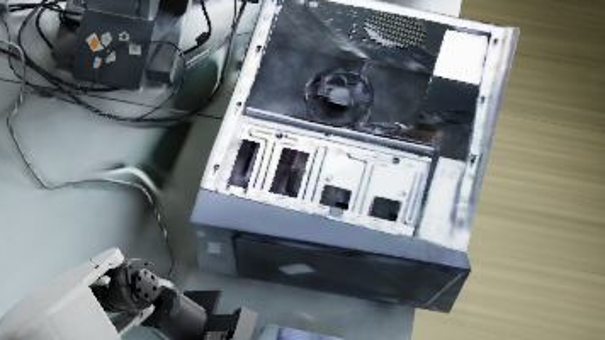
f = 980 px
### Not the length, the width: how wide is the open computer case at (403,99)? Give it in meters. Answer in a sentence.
The open computer case at (403,99) measures 0.35 meters across.

